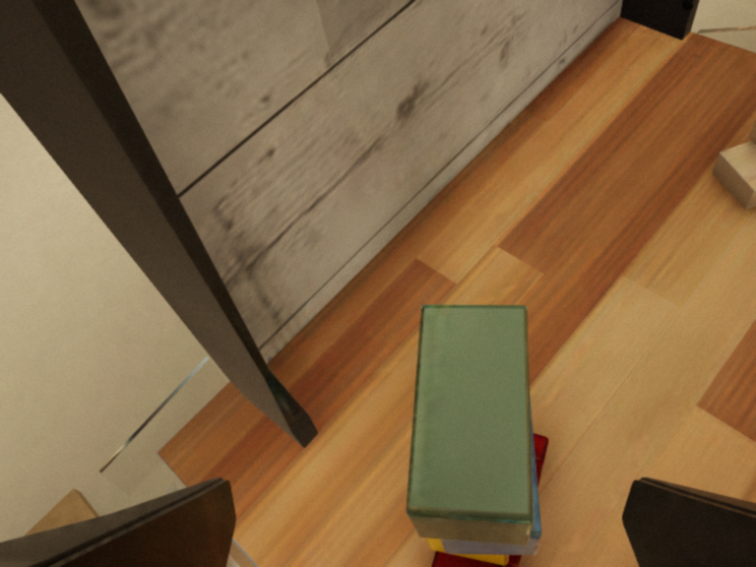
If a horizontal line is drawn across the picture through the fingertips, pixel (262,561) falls below it.
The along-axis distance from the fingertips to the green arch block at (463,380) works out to 0.052m.
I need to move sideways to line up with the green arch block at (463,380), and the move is 0.013m to the right.
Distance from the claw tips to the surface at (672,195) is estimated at 0.274m.
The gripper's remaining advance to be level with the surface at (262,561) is 0.084m.
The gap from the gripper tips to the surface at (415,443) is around 0.046m.
